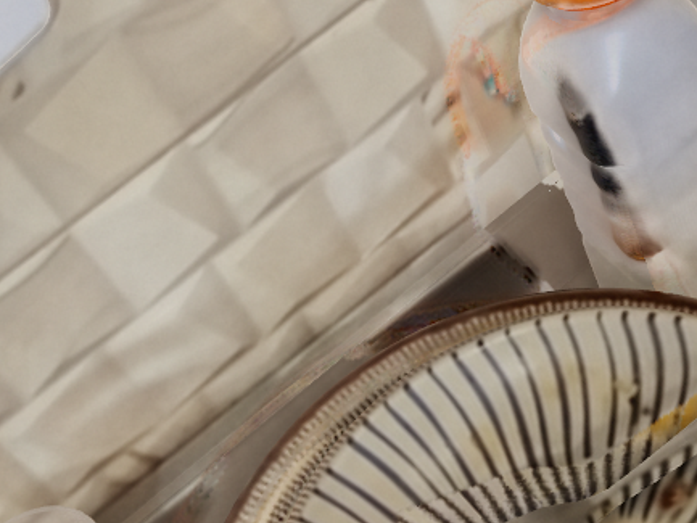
In this image, the depth of the surface at (x=602, y=98) is roughly seventeen inches.
The surface at (x=675, y=406) lies at roughly eighteen inches from the camera.
Along the camera's viewing axis, the surface at (x=506, y=308) is twenty inches out.
In camera coordinates, the surface at (x=340, y=515) has a depth of nineteen inches.
The picture puts the surface at (x=660, y=52) at a depth of seventeen inches.
